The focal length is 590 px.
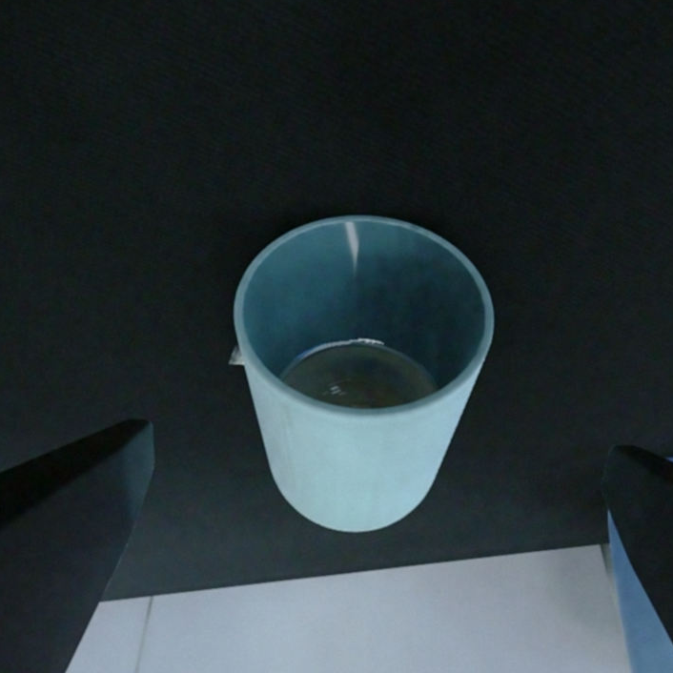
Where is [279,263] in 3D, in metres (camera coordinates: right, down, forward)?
(-0.017, -0.022, 0.181)

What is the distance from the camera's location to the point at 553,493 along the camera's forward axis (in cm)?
34.6

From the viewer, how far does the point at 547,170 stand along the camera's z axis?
16.9cm

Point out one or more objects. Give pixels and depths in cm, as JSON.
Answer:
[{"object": "pale teal cup", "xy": [325, 311], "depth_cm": 21.3}]

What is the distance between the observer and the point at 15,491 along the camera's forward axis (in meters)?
0.074

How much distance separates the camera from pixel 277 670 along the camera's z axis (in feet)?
1.530

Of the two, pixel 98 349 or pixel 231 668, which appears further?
pixel 231 668

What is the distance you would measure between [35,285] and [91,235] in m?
0.037

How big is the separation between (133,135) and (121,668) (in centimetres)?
52.6

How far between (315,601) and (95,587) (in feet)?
1.428

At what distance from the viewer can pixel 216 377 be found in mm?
258

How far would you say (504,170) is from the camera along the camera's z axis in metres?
0.170

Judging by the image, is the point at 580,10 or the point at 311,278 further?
the point at 311,278

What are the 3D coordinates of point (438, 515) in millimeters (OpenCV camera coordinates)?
(65, 114, 377)

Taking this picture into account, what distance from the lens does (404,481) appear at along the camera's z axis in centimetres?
18.3

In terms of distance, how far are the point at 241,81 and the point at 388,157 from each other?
4.5 centimetres

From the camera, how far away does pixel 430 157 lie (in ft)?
0.548
